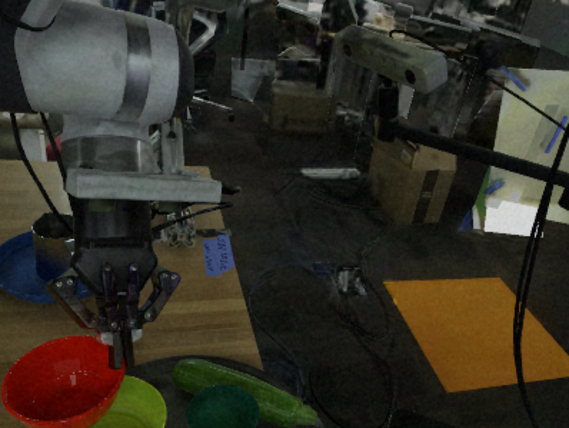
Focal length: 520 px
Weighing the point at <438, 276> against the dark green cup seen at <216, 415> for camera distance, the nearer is the dark green cup seen at <216, 415>.
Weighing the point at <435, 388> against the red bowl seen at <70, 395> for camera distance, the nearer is the red bowl seen at <70, 395>.
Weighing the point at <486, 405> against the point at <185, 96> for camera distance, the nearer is the point at <185, 96>.
